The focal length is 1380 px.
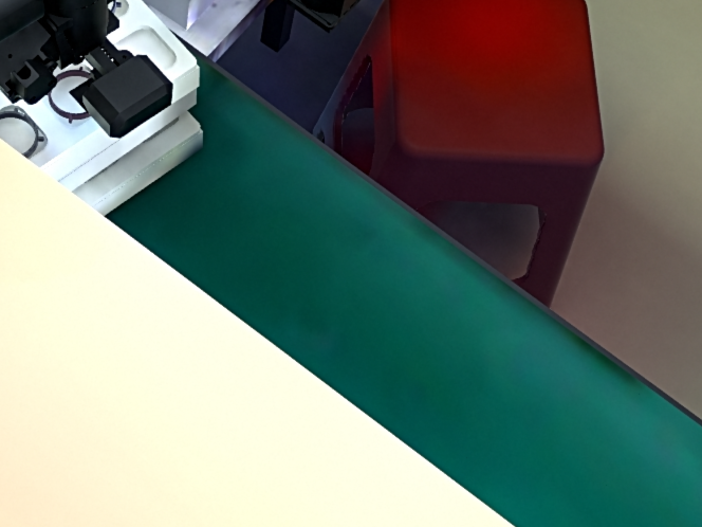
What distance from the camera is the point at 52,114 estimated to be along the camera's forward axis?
1166 millimetres

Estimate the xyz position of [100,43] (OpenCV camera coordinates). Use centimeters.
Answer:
(-19.5, -17.1, 108.3)

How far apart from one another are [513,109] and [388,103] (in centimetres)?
15.5

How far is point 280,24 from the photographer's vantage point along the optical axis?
215.2 centimetres

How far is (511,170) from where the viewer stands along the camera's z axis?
5.578 feet

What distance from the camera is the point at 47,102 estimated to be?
3.861ft

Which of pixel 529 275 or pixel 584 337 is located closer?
pixel 584 337

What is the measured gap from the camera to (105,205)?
124.3cm

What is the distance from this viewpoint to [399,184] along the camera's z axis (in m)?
1.719

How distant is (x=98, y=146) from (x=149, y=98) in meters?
0.142

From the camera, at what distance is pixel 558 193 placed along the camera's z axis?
5.734ft

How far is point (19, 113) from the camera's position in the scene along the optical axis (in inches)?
45.65

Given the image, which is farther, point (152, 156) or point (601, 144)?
point (601, 144)

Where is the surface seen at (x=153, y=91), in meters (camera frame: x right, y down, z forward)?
(-0.152, -0.132, 1.066)

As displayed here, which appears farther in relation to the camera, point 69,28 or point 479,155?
point 479,155

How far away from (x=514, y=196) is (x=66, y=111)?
73.0 centimetres

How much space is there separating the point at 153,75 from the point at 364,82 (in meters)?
0.980
